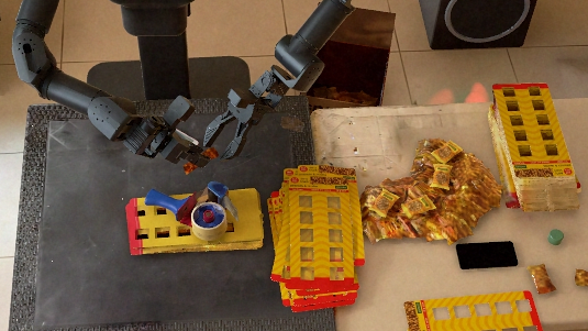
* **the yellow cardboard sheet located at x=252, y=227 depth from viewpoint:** 252 centimetres
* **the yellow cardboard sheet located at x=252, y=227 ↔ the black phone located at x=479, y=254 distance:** 60 centimetres
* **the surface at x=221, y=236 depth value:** 250 centimetres
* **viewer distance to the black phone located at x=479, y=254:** 254 centimetres
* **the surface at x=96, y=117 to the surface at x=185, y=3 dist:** 49 centimetres
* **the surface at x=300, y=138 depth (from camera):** 275 centimetres
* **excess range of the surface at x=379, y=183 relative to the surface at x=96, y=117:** 37 centimetres
